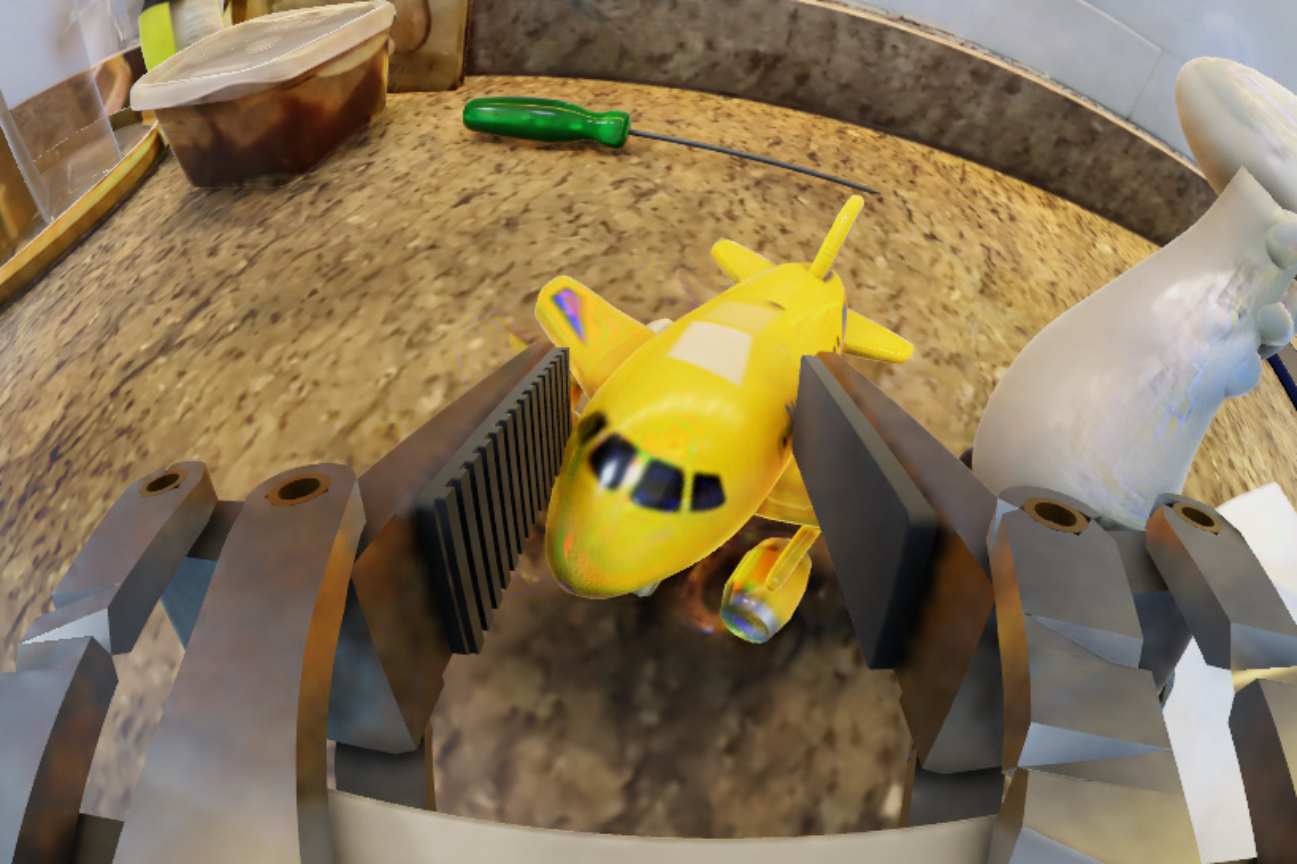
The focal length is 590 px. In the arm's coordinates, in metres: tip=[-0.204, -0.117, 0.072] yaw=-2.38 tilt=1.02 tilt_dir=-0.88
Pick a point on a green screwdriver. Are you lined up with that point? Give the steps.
Green screwdriver: pixel (570, 124)
Spot straight below the gripper: (668, 478)
Gap right in the picture: about -0.056 m
Gap up in the picture: about 0.195 m
Picture right, in the arm's axes = (cos(yaw), sin(yaw)) = (cos(-2.38), sin(-2.38)) = (-0.724, -0.690)
Picture up, in the arm's axes = (-sin(yaw), cos(yaw)) = (0.690, -0.724)
Move = gap right * picture right + gap up * picture up = -0.056 * (-0.724, -0.690) + 0.195 * (0.690, -0.724) = (0.175, -0.103) m
Target = tip + move = (-0.204, -0.117) + (0.175, -0.103) = (-0.029, -0.220) m
Distance to move = sqrt(0.175^2 + (-0.103)^2) = 0.203 m
Lined up (within 0.02 m)? 0.203 >= 0.02, so no
